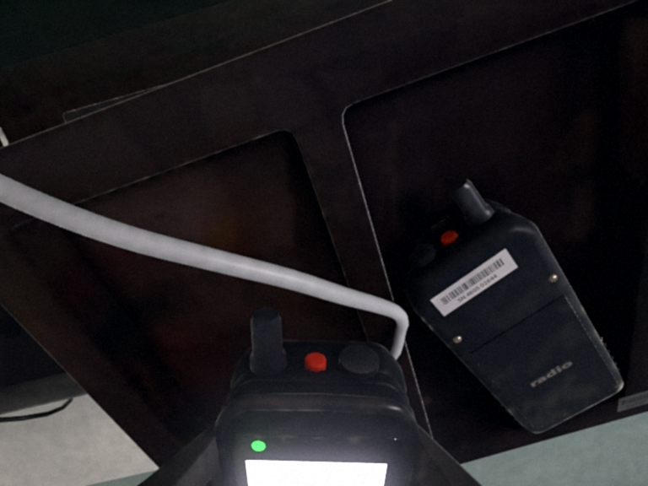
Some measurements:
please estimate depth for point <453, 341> Around 0.13m
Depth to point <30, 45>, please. Around 0.35m
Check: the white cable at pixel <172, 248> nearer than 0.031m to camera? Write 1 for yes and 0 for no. 0
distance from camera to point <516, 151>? Around 0.13m
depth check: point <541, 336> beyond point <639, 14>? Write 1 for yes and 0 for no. 1
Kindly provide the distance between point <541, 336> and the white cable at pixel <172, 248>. Around 0.15m
